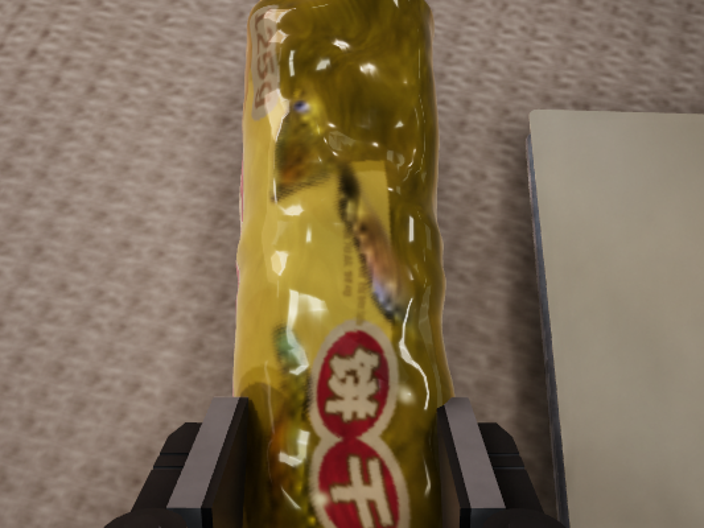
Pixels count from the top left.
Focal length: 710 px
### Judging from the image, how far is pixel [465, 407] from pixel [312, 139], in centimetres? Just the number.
6.2

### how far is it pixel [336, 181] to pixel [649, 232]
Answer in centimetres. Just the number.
10.1

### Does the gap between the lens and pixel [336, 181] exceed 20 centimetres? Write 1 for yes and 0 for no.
0

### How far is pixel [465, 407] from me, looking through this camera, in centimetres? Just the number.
13.1

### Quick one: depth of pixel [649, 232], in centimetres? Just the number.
19.6

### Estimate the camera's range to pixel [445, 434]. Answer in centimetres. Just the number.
12.1

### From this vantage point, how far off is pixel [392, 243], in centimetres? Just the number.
13.8

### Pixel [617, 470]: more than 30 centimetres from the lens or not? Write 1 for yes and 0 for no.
0

